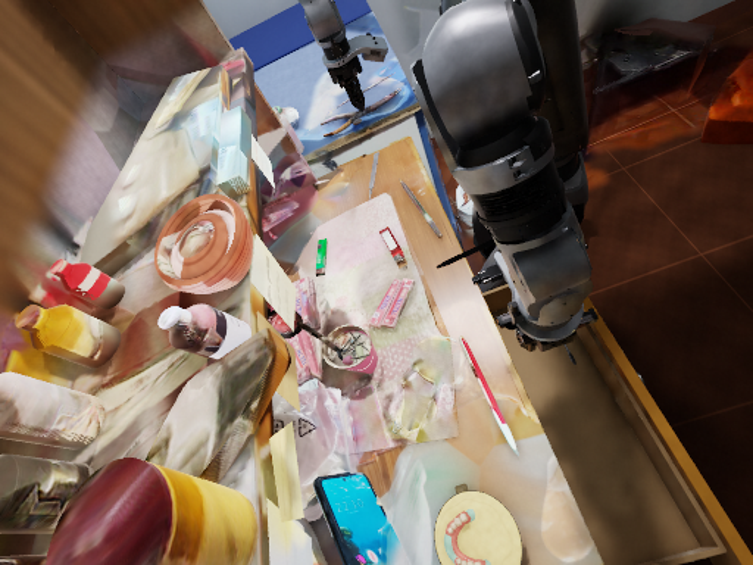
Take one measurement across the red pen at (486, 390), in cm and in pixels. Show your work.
Actual span ≈ 16.2 cm
Opposite edges: (459, 335), (518, 455)
Span in the image = √((518 - 459)² + (455 - 335)²) = 134 px
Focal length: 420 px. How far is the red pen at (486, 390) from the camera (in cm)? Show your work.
Depth = focal length × actual span / span in the image = 420 × 16.2 / 134 = 50.8 cm
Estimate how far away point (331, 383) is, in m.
0.60
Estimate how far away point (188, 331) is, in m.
0.29
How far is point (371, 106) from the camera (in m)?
0.87
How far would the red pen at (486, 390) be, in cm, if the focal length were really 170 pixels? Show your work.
Depth = focal length × actual span / span in the image = 170 × 16.2 / 134 = 20.6 cm
